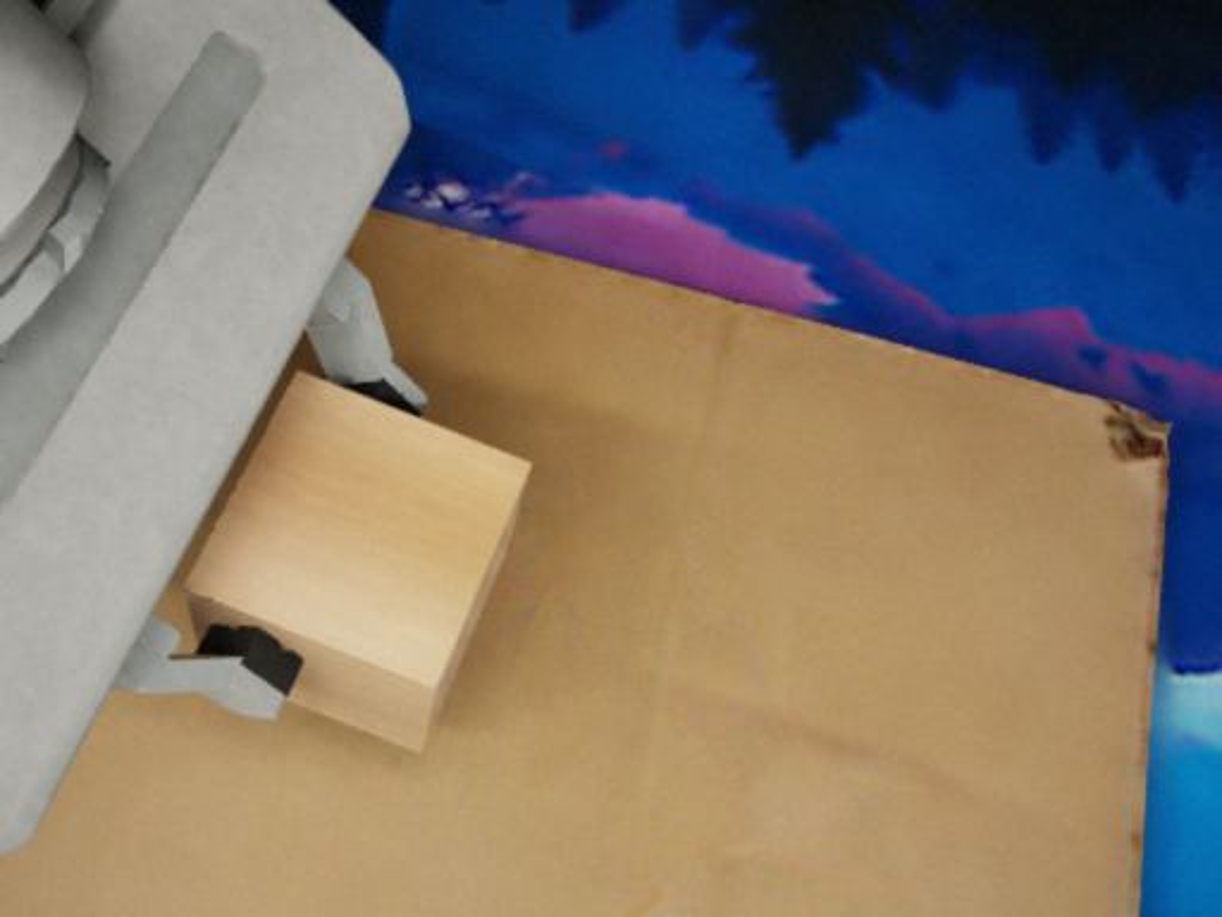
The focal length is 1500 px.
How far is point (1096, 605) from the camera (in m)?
0.442
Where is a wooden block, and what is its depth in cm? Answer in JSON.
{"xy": [361, 595], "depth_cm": 33.1}
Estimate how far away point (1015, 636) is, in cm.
43.5
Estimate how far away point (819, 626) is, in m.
0.429
